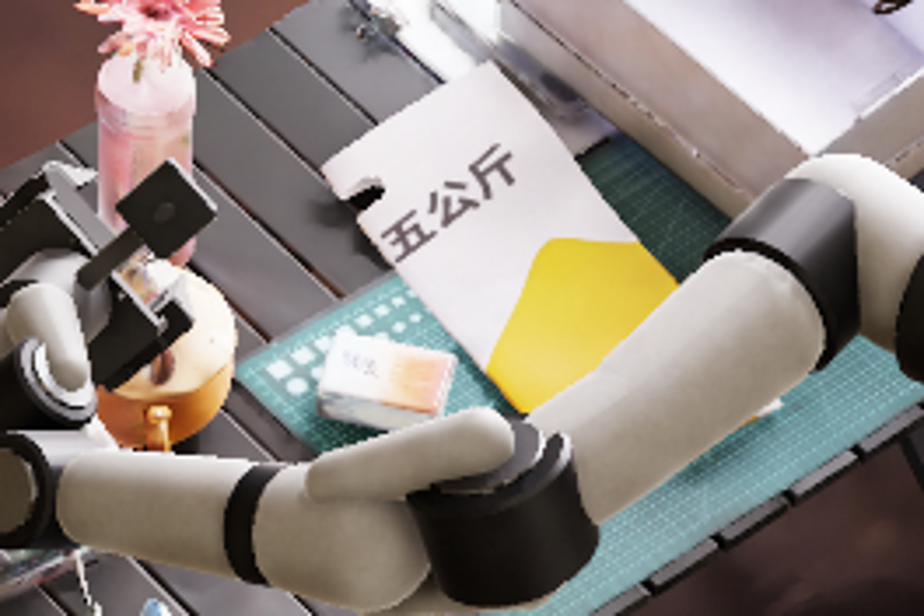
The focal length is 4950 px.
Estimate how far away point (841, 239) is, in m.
2.57
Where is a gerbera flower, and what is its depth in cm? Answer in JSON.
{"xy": [145, 12], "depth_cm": 305.4}
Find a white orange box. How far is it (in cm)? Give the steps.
Location: (348, 393)
Opposite edges: (322, 373), (447, 398)
Size in pixels = sqrt((447 - 322)**2 + (398 - 373)**2) = 127 px
Actual size ~ 8.1 cm
Depth = focal length * actual size / size in pixels = 4950 * 8.1 / 127 = 315.7 cm
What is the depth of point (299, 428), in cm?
312.4
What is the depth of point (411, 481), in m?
2.48
